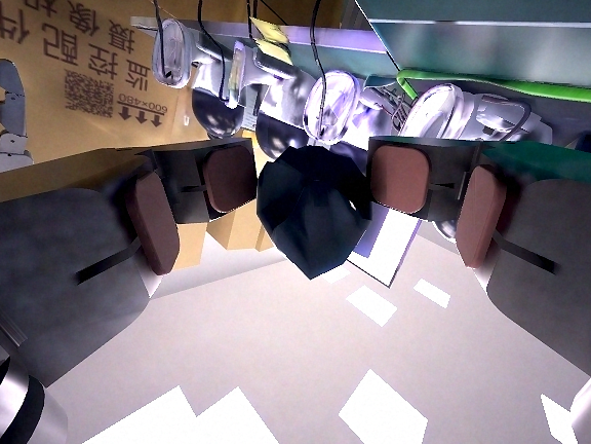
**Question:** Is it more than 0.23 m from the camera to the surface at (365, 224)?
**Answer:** No

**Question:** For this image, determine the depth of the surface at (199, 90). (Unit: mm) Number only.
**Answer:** 457

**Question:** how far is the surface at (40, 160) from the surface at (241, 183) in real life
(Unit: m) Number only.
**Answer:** 0.914

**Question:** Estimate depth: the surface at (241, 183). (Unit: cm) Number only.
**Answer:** 12.4

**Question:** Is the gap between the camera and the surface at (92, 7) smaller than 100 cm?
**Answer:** Yes

